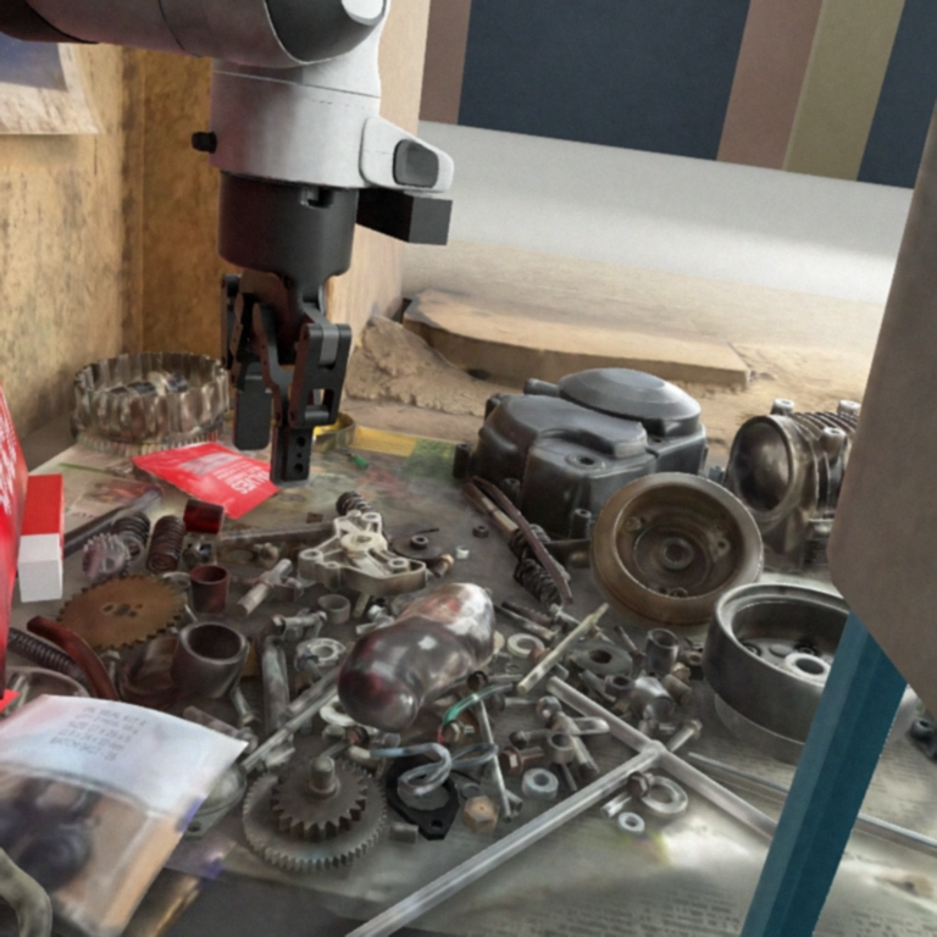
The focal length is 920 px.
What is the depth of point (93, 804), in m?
0.37
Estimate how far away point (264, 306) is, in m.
0.51
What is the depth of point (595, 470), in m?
0.70
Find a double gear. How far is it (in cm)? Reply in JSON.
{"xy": [336, 808], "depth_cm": 39.3}
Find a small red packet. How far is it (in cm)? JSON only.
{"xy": [239, 484], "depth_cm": 69.8}
